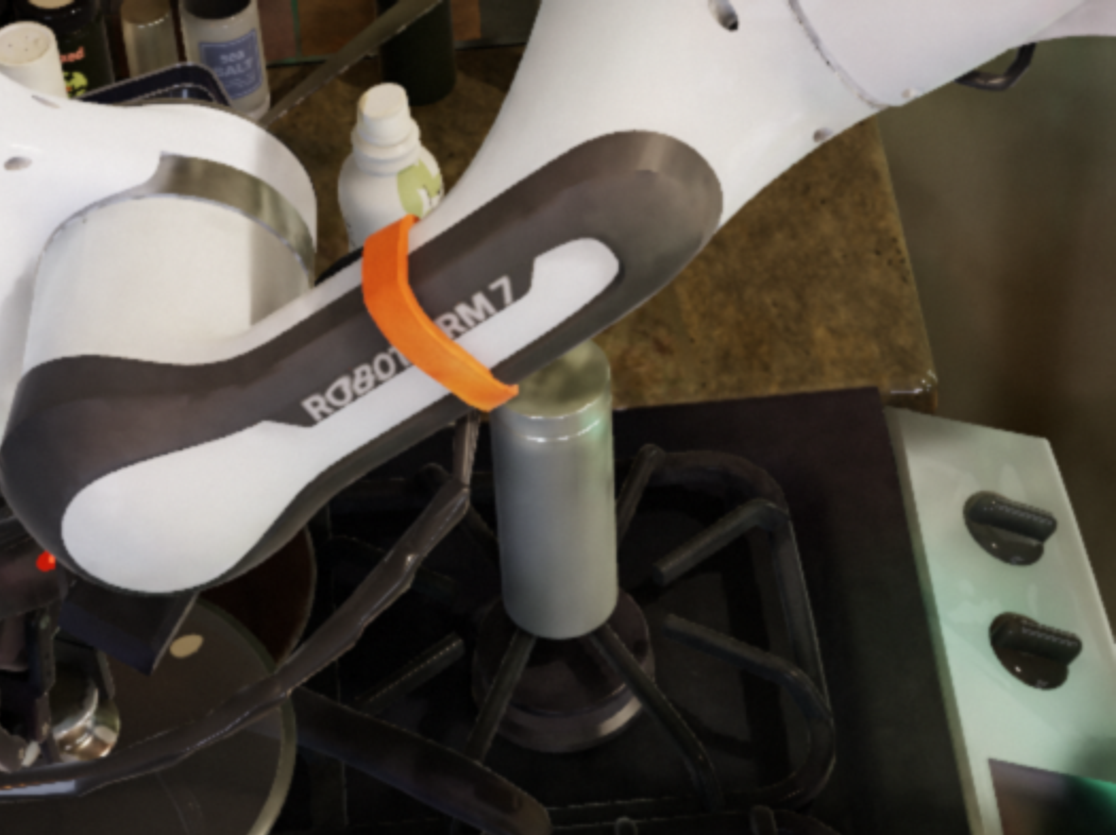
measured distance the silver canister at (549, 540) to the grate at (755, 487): 0.18 m
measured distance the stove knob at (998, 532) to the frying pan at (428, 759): 0.37 m
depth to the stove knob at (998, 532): 1.60 m
